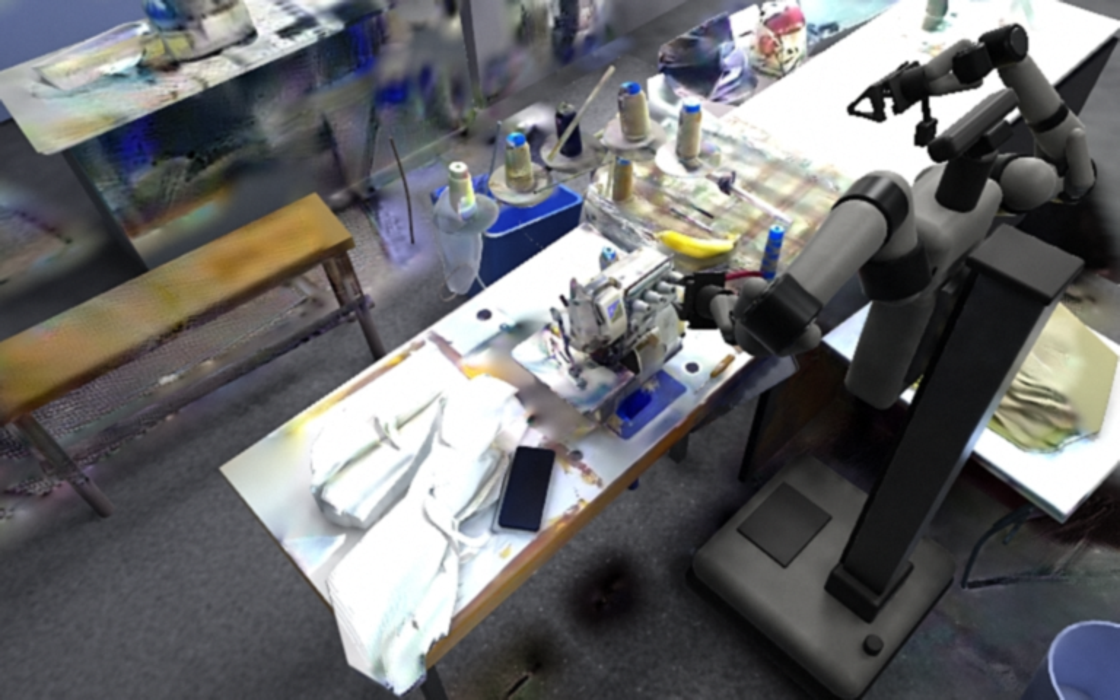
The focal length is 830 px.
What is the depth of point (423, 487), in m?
1.393
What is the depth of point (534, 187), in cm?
169.1
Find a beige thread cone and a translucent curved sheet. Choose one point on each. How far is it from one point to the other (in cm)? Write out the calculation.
Beige thread cone: at (516, 150), depth ≈ 161.8 cm
Translucent curved sheet: at (464, 263), depth ≈ 162.7 cm
Difference in the image plane ≈ 24.2 cm
Depth difference = 162.7 − 161.8 = 0.9 cm
Straight-line distance = √(difference in the image plane² + depth difference²) = √(24.2² + 0.9²) = 24.2 cm
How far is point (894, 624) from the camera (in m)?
1.895
